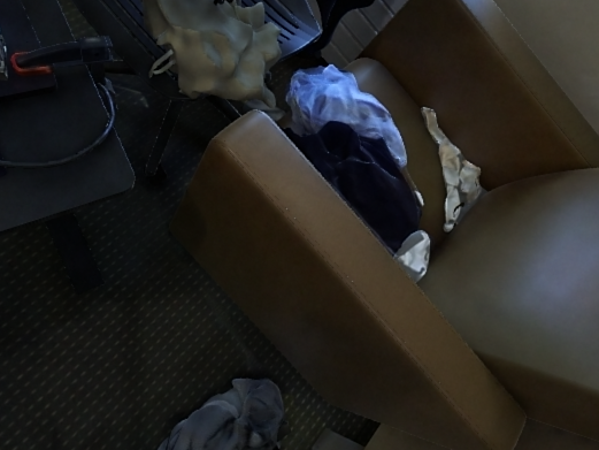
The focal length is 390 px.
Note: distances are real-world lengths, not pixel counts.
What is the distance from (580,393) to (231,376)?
0.867m

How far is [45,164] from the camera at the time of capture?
39.2 cm

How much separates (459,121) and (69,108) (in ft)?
3.106

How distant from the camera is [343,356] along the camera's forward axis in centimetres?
81.5

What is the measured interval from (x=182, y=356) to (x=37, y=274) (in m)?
0.460

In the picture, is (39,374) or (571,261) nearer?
(571,261)

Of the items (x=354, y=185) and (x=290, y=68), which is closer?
(x=354, y=185)

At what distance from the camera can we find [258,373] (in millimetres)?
1205

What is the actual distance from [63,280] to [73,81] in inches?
30.28

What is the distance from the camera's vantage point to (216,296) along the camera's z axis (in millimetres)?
1207

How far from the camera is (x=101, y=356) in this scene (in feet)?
3.387

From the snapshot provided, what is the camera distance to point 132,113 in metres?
1.231

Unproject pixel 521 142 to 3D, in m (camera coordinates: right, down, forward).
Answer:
(0.536, -0.201, 1.014)

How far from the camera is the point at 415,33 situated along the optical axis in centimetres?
100.2

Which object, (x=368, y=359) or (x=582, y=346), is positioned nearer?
(x=582, y=346)

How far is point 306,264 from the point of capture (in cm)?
64.6

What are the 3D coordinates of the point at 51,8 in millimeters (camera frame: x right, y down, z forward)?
(-307, -266, 465)
